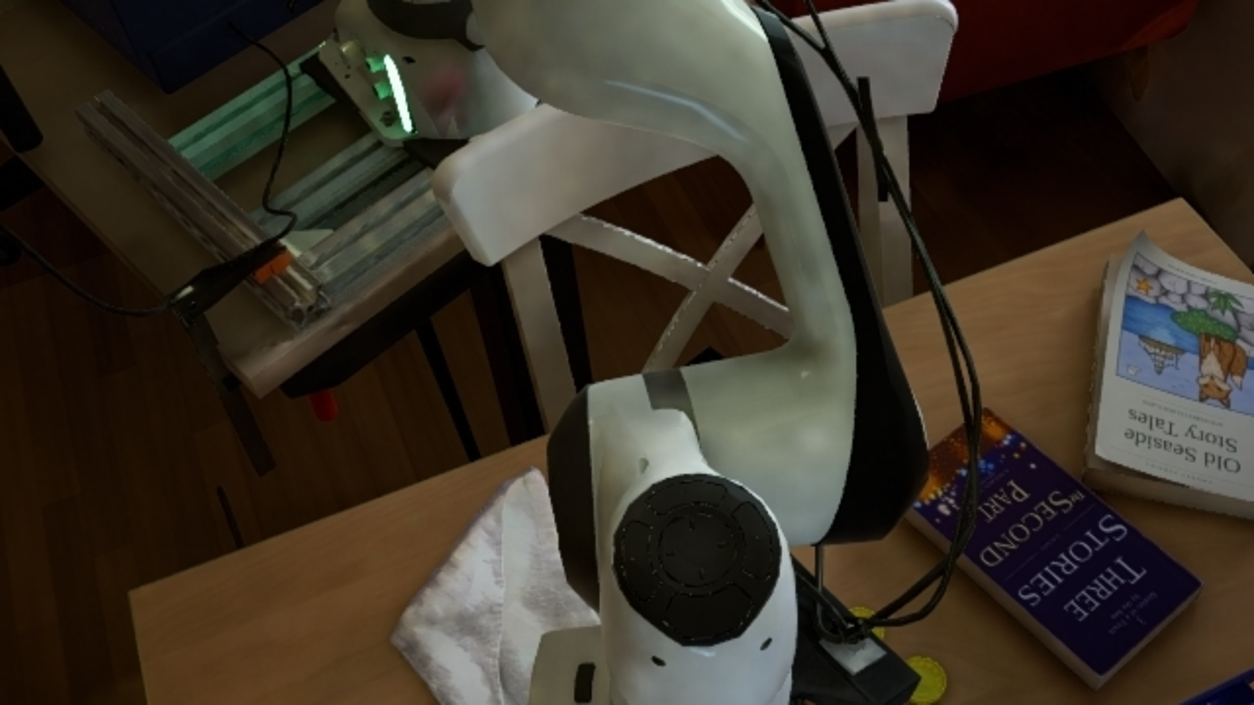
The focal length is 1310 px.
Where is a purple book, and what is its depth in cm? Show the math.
Pixel: (1049, 574)
Endpoints: (1003, 608), (1095, 495)
Apparent size = √((1095 − 1003)² + (608 − 495)²) = 146 px
Physical size ≈ 10.5 cm
Depth = focal length × physical size ÷ apparent size = 1310 × 10.5 ÷ 146 = 94.2 cm
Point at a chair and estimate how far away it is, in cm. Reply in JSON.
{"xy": [504, 196], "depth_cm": 98.6}
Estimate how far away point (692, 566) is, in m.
0.53
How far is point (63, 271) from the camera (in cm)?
216.6
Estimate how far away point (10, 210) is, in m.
2.26
